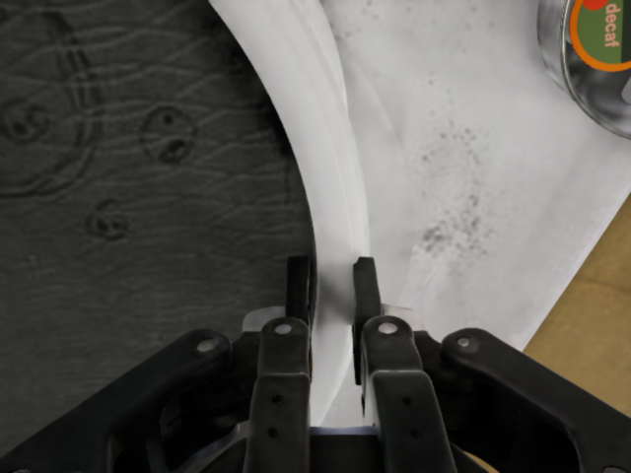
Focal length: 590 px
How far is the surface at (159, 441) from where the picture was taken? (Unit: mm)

127 mm

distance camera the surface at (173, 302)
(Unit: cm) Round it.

20 cm

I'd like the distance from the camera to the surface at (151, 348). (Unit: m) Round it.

0.21 m

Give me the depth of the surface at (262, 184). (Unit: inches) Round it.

7 in

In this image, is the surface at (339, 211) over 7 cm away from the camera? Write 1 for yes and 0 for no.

1

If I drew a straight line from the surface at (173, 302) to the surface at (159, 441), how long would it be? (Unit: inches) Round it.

3 in

